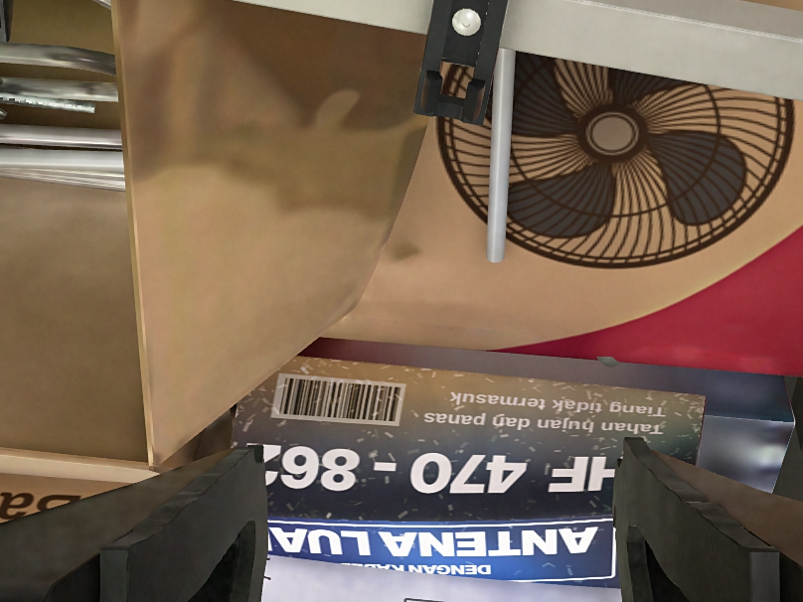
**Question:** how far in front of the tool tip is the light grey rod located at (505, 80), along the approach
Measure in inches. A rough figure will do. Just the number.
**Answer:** 11

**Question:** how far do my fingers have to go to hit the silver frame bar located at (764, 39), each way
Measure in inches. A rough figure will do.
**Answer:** 3 right, 2 up and 4 forward

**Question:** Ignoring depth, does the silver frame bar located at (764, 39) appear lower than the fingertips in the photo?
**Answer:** no

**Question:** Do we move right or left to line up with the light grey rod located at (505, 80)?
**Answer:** right

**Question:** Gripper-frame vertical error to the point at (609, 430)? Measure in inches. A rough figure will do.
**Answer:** 5 down

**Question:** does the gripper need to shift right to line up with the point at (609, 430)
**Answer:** yes

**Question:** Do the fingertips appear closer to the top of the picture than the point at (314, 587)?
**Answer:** yes

